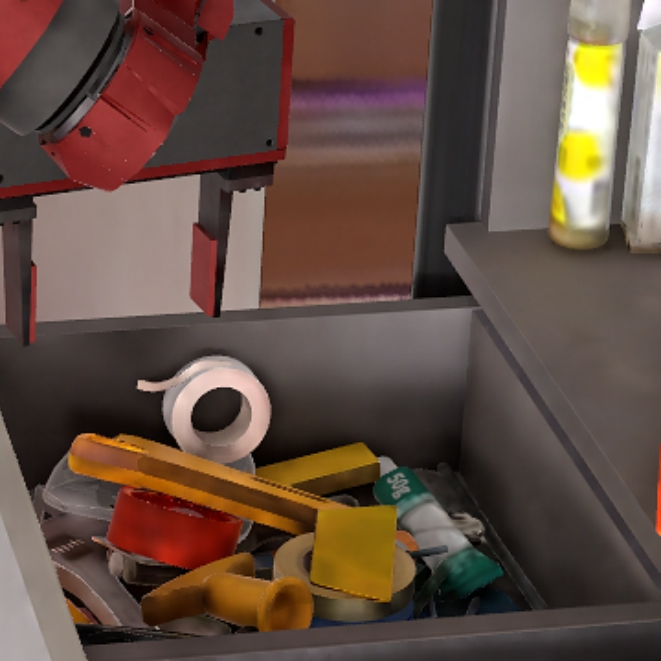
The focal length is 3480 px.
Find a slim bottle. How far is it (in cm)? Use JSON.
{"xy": [604, 68], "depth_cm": 188.7}
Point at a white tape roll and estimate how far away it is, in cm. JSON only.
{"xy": [243, 428], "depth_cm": 192.0}
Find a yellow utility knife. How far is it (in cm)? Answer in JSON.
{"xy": [296, 518], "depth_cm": 184.3}
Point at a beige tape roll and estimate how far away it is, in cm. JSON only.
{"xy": [338, 604], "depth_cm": 174.8}
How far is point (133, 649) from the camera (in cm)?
160.6
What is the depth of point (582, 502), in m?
1.77
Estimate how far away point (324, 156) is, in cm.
219.8
